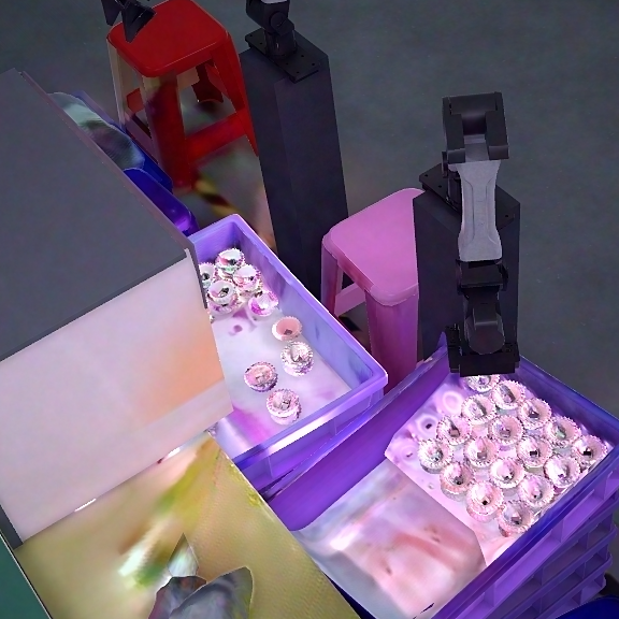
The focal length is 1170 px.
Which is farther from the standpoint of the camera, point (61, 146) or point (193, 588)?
point (61, 146)

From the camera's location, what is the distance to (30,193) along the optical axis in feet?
5.634

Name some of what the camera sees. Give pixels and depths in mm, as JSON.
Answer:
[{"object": "grey-topped box", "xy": [45, 372], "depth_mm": 1586}]

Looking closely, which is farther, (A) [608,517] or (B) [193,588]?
(A) [608,517]

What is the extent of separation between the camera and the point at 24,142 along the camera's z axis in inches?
70.87

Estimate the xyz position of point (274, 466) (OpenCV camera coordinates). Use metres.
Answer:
(-0.064, 0.289, 2.137)

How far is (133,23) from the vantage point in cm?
219.6

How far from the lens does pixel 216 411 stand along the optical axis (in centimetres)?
185.1

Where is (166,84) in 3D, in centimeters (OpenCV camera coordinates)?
(-38.2, -60.0, 311.7)

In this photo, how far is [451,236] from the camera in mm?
2108

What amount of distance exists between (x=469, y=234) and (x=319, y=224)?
1012 millimetres

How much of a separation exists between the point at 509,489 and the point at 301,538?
0.367 m

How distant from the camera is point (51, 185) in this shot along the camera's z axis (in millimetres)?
1725

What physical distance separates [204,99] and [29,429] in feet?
7.082

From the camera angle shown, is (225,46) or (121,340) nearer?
(121,340)

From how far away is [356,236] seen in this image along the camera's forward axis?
8.441 feet

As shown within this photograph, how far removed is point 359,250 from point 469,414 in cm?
59.5

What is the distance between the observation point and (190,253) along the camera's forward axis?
5.331 feet
